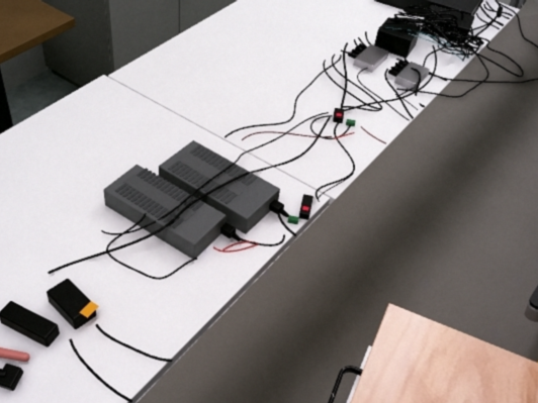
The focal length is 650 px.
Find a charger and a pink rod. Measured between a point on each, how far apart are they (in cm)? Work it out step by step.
Charger: pixel (144, 196), depth ≈ 132.2 cm
Pink rod: pixel (8, 355), depth ≈ 108.8 cm
Offset in the image plane ≈ 33.1 cm
Depth offset = 132.2 - 108.8 = 23.4 cm
Total distance = √(offset in the image plane² + depth offset²) = √(33.1² + 23.4²) = 40.5 cm
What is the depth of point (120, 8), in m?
2.483
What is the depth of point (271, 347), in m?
1.138
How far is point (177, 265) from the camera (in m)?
1.265
